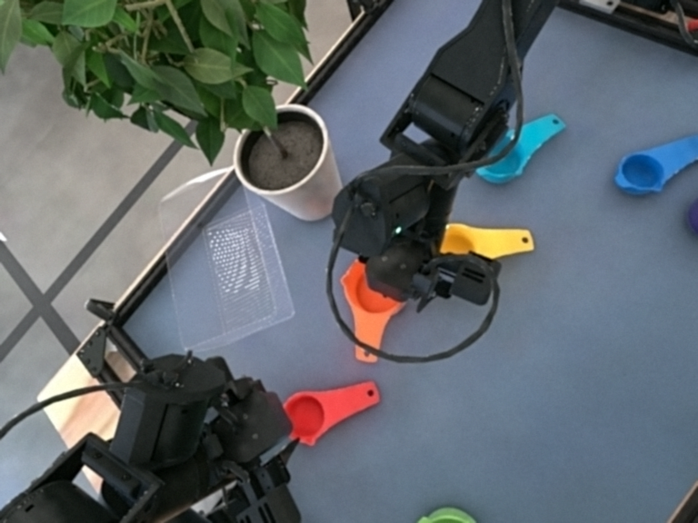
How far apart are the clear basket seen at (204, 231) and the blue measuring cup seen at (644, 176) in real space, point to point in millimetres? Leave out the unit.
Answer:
654
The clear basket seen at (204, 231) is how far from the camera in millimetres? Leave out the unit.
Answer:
659
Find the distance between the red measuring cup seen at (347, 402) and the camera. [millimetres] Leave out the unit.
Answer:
511
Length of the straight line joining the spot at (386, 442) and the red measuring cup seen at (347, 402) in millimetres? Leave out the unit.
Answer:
72
